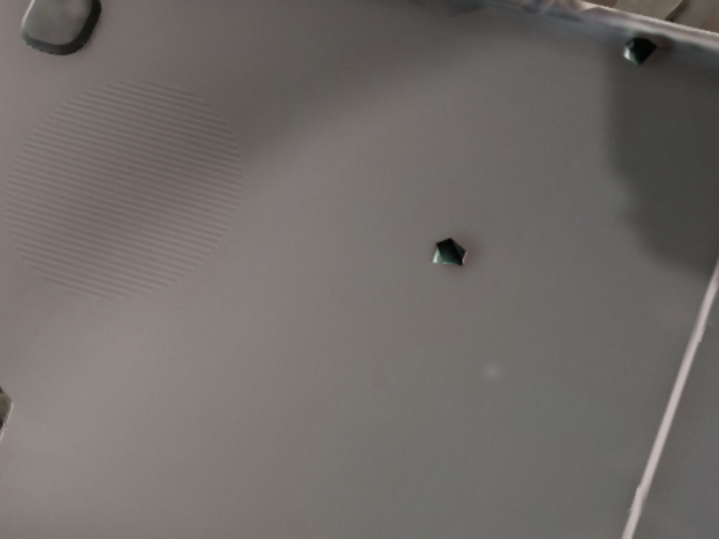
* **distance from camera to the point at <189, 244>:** 0.359 meters
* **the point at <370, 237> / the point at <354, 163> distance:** 0.014 meters
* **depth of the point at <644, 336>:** 0.338 meters
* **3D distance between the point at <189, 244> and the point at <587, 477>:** 0.079 meters
